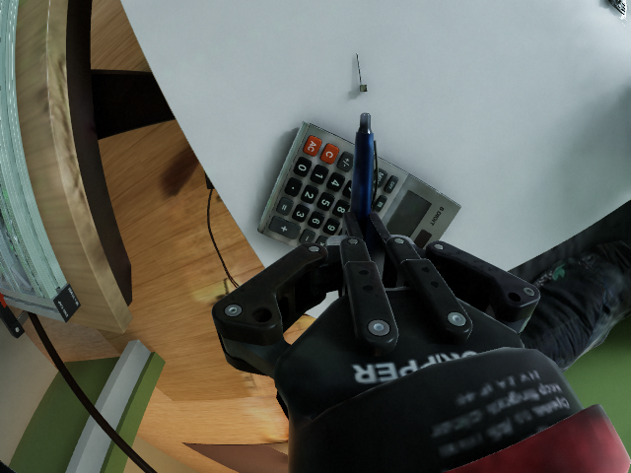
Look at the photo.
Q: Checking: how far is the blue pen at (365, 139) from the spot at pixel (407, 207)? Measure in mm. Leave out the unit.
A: 92
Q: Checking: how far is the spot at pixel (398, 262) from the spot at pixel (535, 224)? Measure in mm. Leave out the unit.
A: 250
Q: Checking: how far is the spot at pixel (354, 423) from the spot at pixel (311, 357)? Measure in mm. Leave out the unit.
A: 34
